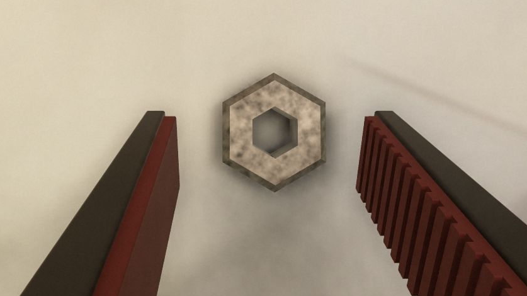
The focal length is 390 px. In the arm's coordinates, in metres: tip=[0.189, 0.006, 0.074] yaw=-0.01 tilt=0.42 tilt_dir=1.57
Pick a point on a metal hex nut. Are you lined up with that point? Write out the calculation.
Metal hex nut: pixel (303, 119)
Where the gripper would land: (261, 145)
Gap right in the picture ≈ 0.011 m
Gap up in the picture ≈ 0.008 m
Picture right, in the arm's axes = (cos(yaw), sin(yaw)) = (cos(-0.01), sin(-0.01)) = (1.000, -0.010)
Picture up, in the arm's axes = (-sin(yaw), cos(yaw)) = (0.010, 1.000)
Move = gap right × picture right + gap up × picture up = 0.011 × (1.000, -0.010) + 0.008 × (0.010, 1.000) = (0.011, 0.008) m
New position = tip + move = (0.189, 0.006) + (0.011, 0.008) = (0.200, 0.014) m
Distance to move = √(0.011² + 0.008²) = 0.014 m
Lined up (within 0.02 m)? 0.014 < 0.02, so yes
